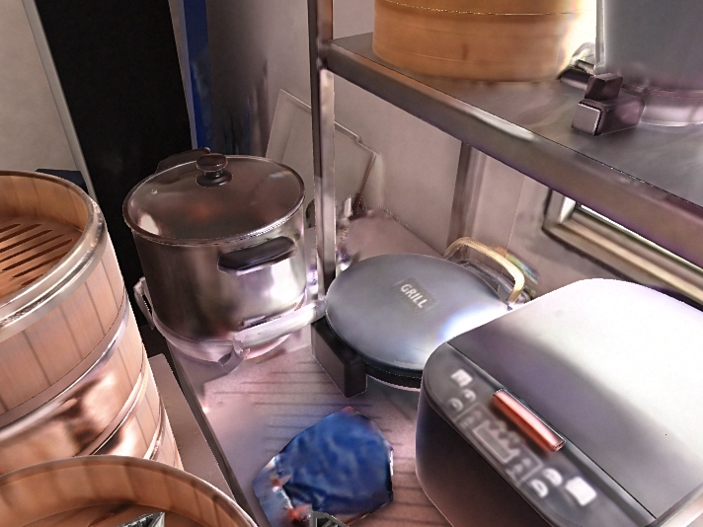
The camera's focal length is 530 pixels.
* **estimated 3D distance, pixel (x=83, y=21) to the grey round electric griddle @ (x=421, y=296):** 1256 mm.
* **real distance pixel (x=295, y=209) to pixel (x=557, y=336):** 386 mm.
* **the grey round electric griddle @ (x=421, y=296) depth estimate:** 804 mm.
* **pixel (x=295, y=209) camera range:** 762 mm.
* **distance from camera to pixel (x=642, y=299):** 658 mm.
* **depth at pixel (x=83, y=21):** 1425 mm.
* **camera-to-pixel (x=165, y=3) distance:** 1514 mm.
